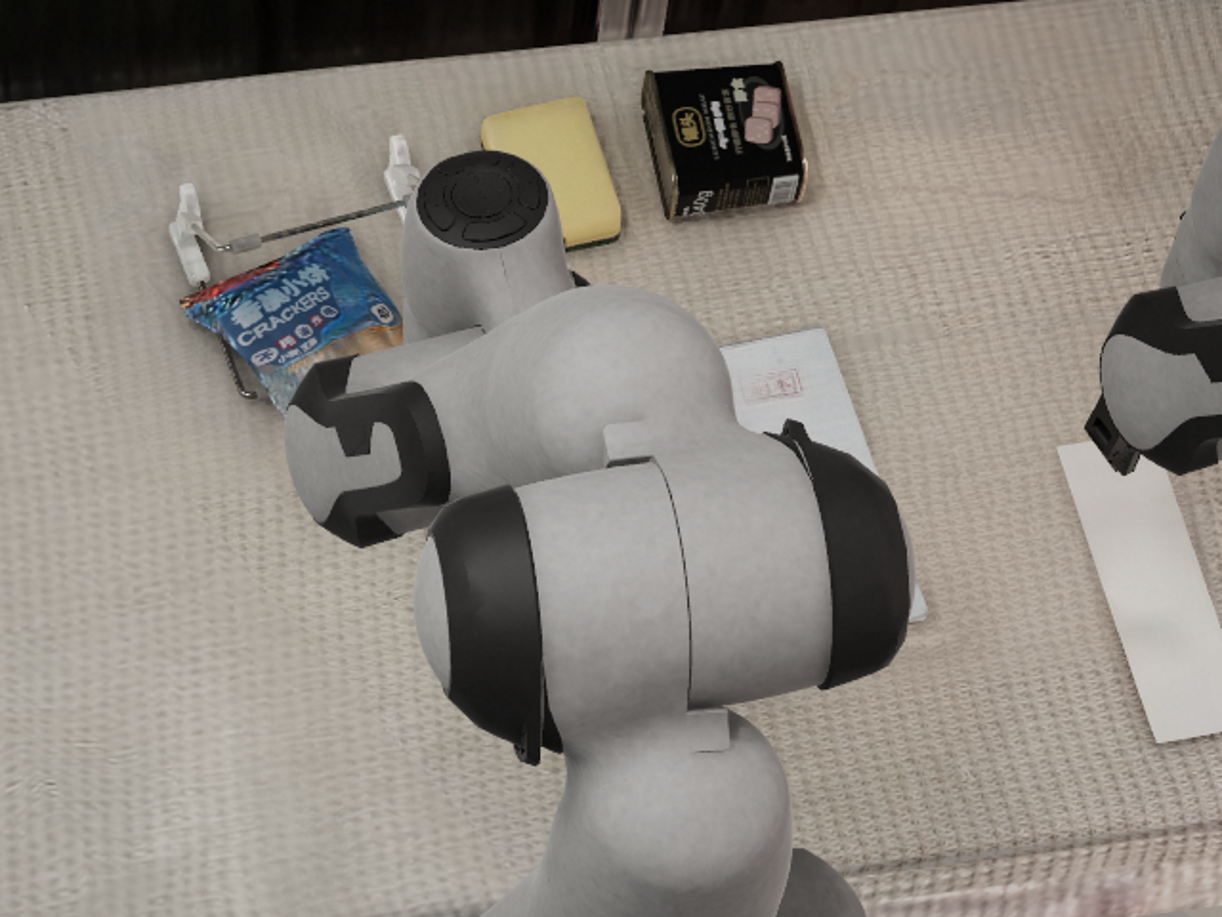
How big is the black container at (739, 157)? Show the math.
Physical size ≈ 10.1 cm
Edges: (649, 147), (797, 125)
Size in the image = √((797 − 649)² + (147 − 125)²) = 150 px
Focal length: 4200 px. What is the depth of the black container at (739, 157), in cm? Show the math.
Depth = focal length × physical size / size in the image = 4200 × 10.1 / 150 = 282.8 cm
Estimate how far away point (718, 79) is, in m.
2.696
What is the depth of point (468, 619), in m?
1.781
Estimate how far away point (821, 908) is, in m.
2.066
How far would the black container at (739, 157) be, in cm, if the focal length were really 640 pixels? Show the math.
Depth = focal length × physical size / size in the image = 640 × 10.1 / 150 = 43.1 cm
